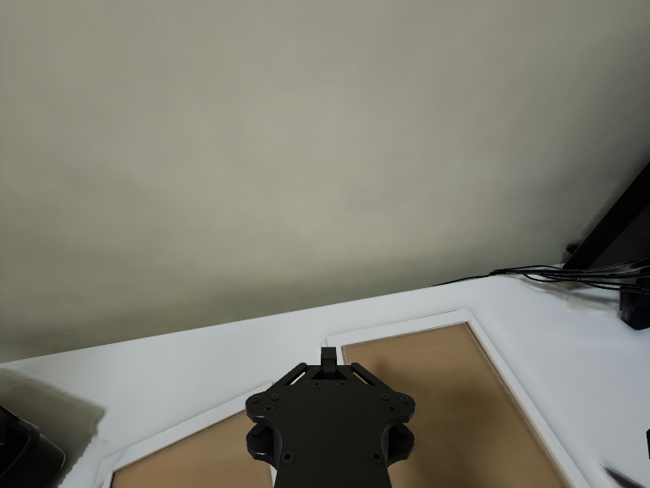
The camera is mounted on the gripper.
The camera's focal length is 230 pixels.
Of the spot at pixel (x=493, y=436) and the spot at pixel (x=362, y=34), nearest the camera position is the spot at pixel (x=362, y=34).
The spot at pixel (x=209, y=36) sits 212 mm from the camera.
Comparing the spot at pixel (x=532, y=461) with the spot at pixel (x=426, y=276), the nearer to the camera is the spot at pixel (x=532, y=461).
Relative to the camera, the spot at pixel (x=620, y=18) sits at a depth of 236 mm.
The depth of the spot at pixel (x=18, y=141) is 250 mm.
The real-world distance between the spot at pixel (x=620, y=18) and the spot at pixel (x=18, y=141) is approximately 635 mm.
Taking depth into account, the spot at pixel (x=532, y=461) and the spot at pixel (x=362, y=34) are 477 mm apart.
